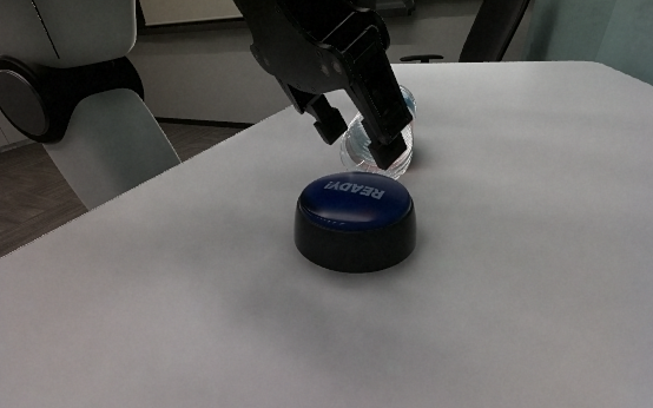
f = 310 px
Depth comparison between the point at [143, 320] and the point at [90, 208]: which is farther?
Answer:
The point at [90, 208].
The point at [204, 201] vs the point at [589, 400]: how much deeper into the scene is the first? Answer in m.
Answer:
~0.155 meters.
Which is the far one, the point at [123, 203] or the point at [495, 114]?
Answer:
The point at [495, 114].
Please report the distance between the lens and the point at [367, 359]. Answer in m.
Answer:
~0.147 meters.
How far does the point at [143, 320] sit from the point at [589, 400]? Answer in m.
Answer:
~0.210 meters.
How far apart, point to point, are the point at [495, 114] and the point at [204, 201]? Answer in m.
Answer:
~0.425 meters.
